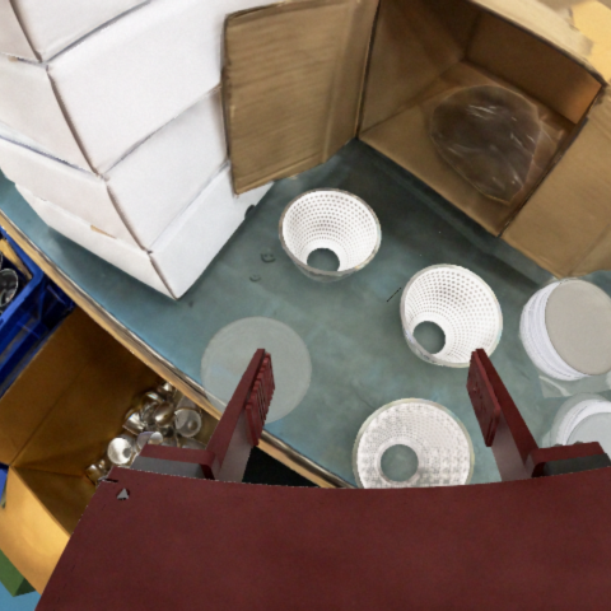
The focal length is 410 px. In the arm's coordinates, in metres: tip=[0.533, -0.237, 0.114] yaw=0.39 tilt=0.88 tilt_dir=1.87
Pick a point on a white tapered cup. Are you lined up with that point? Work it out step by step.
White tapered cup: pixel (433, 438)
Going straight down, the gripper lands at: (350, 411)
Offset right in the image ≈ 0.055 m
Offset up in the image ≈ -0.023 m
Image right, in the arm's axes = (cos(yaw), sin(yaw)) = (cos(0.39), sin(0.39)) = (0.925, 0.380)
Image up, in the arm's axes = (-sin(yaw), cos(yaw)) = (-0.380, 0.925)
Move = offset right · image right + offset up · image up = 0.055 · (0.925, 0.380) + (-0.023) · (-0.380, 0.925) = (0.060, 0.000) m
New position = tip + move = (0.533, -0.237) + (0.060, 0.000) = (0.593, -0.237) m
Length of the move = √(0.060² + 0.000²) = 0.060 m
Lined up (within 0.02 m)? 0.060 ≥ 0.02, so no
